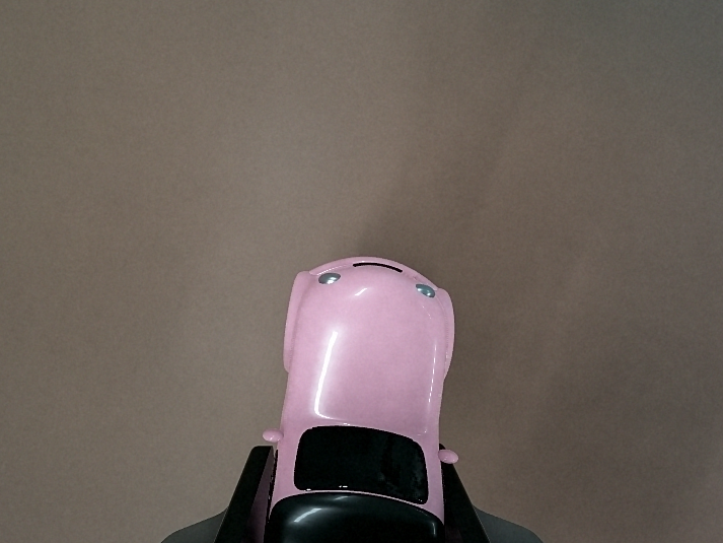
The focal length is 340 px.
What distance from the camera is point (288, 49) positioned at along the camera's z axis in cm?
19.9

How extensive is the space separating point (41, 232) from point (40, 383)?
0.102 metres

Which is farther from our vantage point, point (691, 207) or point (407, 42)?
point (691, 207)

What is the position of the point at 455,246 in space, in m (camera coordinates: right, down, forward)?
(0.060, -0.017, 0.222)

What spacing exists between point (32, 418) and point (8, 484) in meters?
0.054

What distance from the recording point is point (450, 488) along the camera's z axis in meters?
0.087

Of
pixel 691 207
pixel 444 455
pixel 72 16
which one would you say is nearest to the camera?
pixel 444 455

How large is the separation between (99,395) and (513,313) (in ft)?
0.932

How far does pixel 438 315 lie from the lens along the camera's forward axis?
9.3cm

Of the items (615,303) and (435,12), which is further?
(615,303)

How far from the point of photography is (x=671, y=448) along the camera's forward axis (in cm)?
25.0

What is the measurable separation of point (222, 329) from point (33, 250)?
5.15 inches

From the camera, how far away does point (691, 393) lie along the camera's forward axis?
24.6 centimetres

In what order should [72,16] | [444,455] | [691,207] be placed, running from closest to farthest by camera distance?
[444,455], [72,16], [691,207]

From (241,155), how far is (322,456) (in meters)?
0.183

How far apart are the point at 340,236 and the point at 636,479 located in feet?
0.883

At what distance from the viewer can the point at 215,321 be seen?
0.217m

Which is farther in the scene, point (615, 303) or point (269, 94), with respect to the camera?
point (615, 303)

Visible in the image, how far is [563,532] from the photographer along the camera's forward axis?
25.4cm

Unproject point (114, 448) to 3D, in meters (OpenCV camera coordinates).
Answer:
(-0.172, 0.122, 0.223)

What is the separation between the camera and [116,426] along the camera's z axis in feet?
0.726

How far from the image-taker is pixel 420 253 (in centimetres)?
22.1

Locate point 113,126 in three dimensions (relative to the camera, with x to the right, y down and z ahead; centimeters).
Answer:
(-15.5, -9.0, 19.7)
